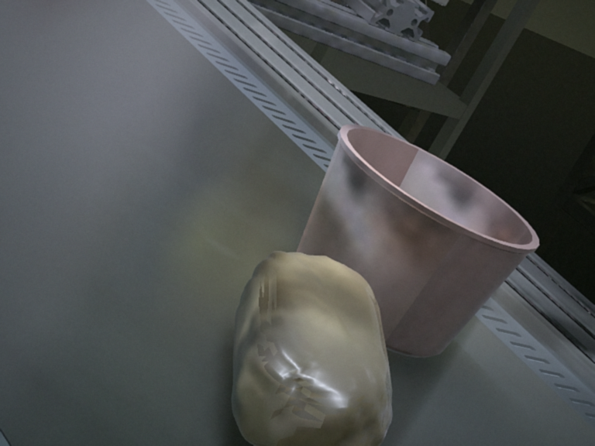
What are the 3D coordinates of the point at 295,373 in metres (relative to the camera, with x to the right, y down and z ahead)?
(-0.001, 0.045, 0.497)

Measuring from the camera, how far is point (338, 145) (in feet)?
2.16

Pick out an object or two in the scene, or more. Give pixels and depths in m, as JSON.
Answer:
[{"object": "pink container", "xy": [393, 223], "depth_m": 0.630}]

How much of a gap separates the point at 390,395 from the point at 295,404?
43 mm

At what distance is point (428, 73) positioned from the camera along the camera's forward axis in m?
1.42

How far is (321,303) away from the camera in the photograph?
543 mm

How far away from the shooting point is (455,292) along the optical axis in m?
0.64

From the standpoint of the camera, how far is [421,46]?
1.40m

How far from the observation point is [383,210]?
631 millimetres

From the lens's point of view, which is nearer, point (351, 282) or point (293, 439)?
point (293, 439)

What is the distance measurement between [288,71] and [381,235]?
416 mm

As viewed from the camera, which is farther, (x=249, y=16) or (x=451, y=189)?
(x=249, y=16)

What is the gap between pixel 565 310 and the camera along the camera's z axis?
86.9cm

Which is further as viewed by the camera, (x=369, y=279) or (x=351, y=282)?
(x=369, y=279)

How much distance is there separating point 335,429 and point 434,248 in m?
0.15

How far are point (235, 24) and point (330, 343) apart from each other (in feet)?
1.94

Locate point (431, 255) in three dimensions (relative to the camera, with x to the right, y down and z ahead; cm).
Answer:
(5.1, 1.2, 63.1)

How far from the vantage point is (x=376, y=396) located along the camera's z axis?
504 millimetres
